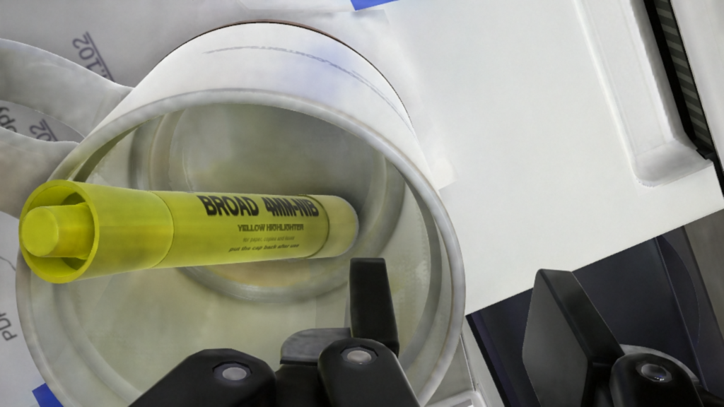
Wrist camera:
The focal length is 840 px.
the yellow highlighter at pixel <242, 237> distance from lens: 192 mm
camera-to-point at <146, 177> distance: 237 mm
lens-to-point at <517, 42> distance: 266 mm
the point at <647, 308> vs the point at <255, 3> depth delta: 236 mm
